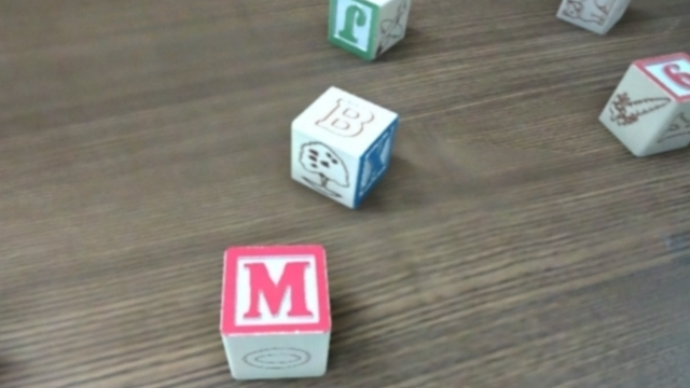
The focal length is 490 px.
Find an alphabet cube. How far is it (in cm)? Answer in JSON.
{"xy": [288, 331], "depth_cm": 13.3}
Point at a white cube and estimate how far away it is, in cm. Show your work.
Location: (332, 125)
Endpoints: (317, 191), (363, 99)
Apparent size = sqrt((363 - 317)^2 + (191 - 99)^2) = 103 px
Actual size ≈ 4.0 cm
Depth = focal length * actual size / apparent size = 490 * 4.0 / 103 = 19.0 cm
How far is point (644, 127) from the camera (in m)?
0.217
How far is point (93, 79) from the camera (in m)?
0.243
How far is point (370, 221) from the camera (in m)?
0.196
